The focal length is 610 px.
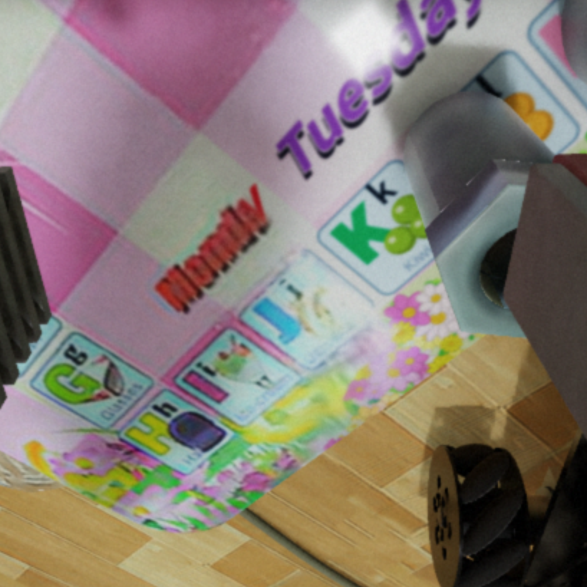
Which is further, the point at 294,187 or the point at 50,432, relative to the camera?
the point at 50,432

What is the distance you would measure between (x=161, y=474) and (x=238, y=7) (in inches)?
6.92

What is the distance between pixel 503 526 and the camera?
554 mm

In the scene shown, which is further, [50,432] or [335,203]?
[50,432]

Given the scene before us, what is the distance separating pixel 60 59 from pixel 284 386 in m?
0.12

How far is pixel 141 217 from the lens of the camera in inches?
7.25

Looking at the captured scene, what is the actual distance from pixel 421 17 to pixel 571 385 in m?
0.12

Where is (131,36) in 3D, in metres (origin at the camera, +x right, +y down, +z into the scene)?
(-0.041, -0.065, 0.157)

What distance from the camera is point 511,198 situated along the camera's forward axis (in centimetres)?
10.9

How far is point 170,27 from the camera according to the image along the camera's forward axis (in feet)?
0.51

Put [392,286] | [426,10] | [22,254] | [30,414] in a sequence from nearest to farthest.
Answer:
[22,254] < [426,10] < [392,286] < [30,414]

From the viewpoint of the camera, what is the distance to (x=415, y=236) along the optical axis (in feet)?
0.61

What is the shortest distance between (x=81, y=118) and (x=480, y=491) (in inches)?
20.41

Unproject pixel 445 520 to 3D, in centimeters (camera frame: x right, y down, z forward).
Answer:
(15.4, 23.0, 61.4)

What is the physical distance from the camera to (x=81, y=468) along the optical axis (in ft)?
0.80

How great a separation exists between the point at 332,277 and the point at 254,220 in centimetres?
3.1

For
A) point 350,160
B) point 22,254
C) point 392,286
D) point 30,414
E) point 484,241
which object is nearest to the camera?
point 22,254

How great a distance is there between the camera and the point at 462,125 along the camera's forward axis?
143 millimetres

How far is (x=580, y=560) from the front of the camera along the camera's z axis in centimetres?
56.5

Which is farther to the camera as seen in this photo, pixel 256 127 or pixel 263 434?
pixel 263 434

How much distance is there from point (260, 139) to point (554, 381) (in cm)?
12.4

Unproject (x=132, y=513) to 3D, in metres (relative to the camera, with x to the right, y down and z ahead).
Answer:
(-0.070, 0.095, 0.259)

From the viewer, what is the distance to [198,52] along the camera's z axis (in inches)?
6.25
